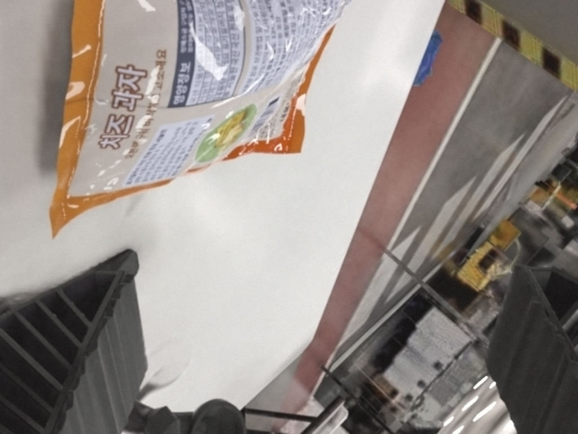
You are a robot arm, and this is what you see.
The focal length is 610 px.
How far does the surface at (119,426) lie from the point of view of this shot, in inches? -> 4.3 inches
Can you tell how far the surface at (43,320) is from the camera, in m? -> 0.103 meters
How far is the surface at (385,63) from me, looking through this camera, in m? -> 0.620 meters
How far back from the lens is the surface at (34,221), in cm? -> 38.3 centimeters
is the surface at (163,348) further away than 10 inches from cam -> Yes
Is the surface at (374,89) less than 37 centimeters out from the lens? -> No
